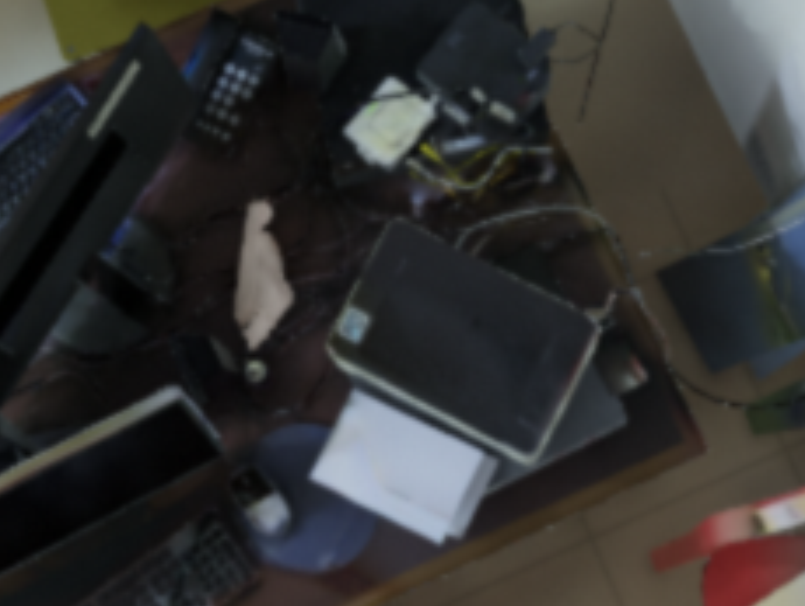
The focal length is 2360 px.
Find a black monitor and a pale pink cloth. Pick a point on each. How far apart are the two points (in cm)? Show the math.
Black monitor: at (68, 253), depth ≈ 342.7 cm
Pale pink cloth: at (260, 310), depth ≈ 368.6 cm
Offset across the image ≈ 27.1 cm
Depth offset = 368.6 − 342.7 = 25.9 cm
Total distance = √(offset across the image² + depth offset²) = √(27.1² + 25.9²) = 37.5 cm
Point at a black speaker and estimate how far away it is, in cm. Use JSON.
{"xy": [320, 64], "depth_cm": 355.5}
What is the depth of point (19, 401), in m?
3.677
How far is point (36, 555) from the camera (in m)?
3.566
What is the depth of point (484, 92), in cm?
359.9
